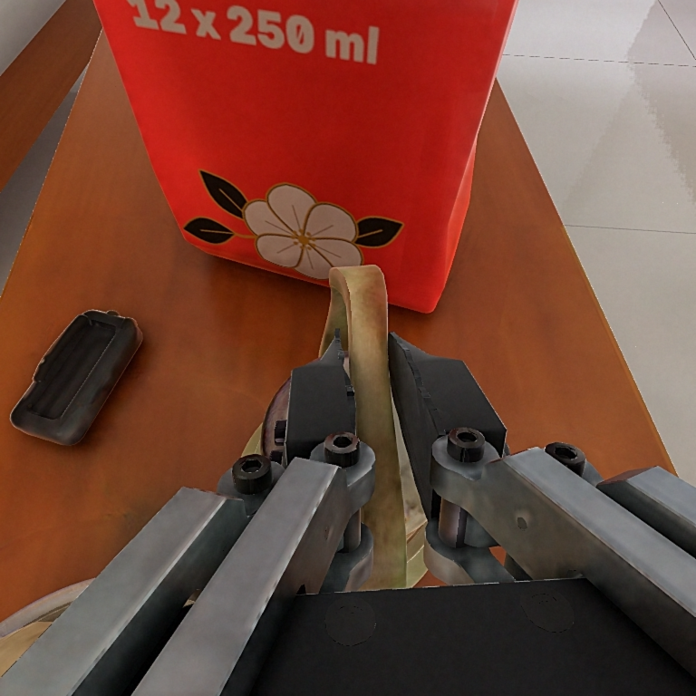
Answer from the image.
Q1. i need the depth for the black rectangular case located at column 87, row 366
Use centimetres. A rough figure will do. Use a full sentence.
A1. In this image, the depth of the black rectangular case located at column 87, row 366 is roughly 35 cm.

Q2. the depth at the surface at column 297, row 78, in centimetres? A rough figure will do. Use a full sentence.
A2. The range from the camera to the surface at column 297, row 78 is 25 cm.

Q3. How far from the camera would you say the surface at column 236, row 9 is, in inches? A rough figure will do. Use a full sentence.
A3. In this image, the depth of the surface at column 236, row 9 is roughly 9 in.

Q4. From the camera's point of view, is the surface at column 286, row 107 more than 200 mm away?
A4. Yes.

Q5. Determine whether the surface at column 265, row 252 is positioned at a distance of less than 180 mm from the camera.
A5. No.

